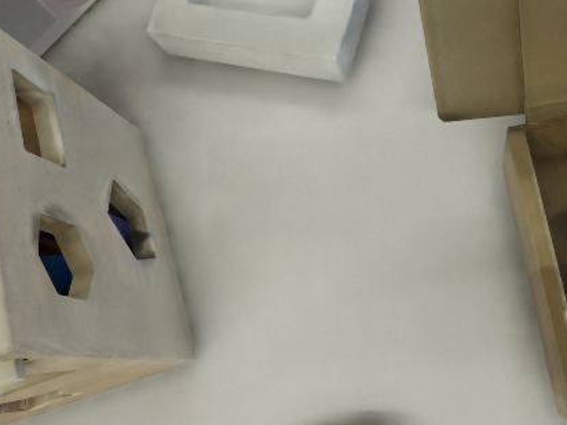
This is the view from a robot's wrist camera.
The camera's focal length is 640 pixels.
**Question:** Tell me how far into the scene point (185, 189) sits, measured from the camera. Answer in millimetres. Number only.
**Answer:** 358

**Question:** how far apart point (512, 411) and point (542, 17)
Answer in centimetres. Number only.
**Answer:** 16.9

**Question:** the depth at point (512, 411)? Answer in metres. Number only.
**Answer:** 0.283

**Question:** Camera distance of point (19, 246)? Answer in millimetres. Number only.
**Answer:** 224

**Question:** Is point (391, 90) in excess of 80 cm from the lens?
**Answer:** no

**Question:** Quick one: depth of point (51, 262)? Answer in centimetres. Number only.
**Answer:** 31.3

